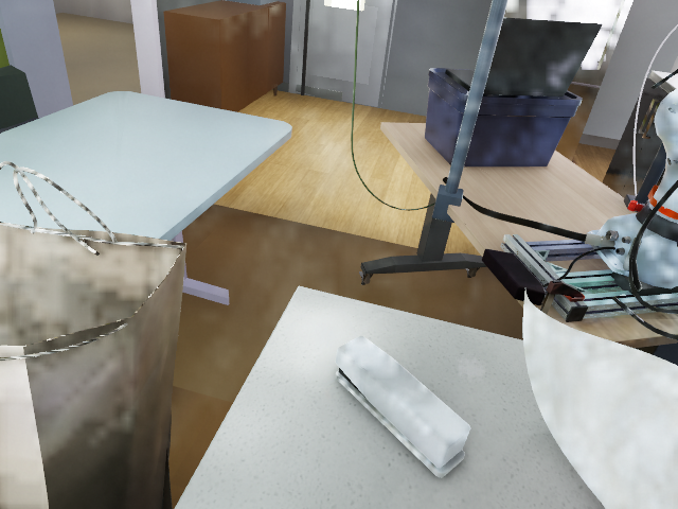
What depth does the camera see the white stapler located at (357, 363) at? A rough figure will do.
0.5 meters
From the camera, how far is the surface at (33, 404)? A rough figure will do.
0.4 meters
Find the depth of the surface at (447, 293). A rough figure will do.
2.3 meters
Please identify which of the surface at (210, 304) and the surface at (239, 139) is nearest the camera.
The surface at (239, 139)
